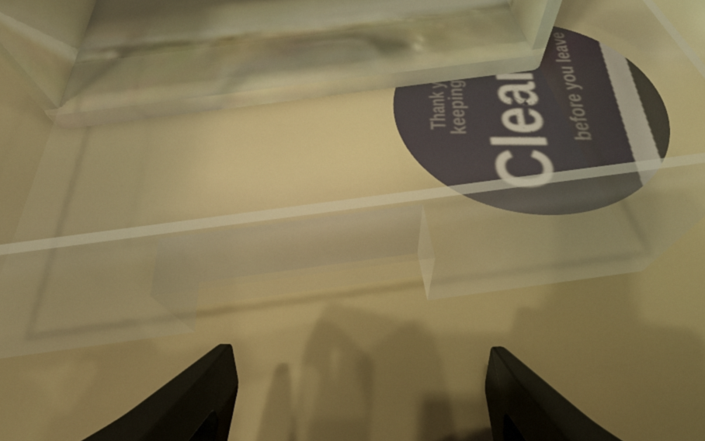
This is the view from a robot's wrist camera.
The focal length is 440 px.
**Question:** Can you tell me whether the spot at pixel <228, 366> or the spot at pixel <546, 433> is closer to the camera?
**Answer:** The spot at pixel <546, 433>

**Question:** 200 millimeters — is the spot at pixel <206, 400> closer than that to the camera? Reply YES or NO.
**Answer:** YES

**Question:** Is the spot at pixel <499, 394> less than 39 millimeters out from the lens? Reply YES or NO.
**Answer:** NO

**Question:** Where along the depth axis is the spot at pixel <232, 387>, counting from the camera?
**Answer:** 107 millimeters

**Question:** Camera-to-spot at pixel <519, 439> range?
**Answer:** 92 millimeters

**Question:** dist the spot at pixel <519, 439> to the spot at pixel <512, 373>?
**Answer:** 16 millimeters

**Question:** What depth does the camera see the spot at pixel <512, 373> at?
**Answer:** 88 millimeters

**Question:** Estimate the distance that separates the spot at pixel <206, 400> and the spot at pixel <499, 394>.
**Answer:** 63 millimeters

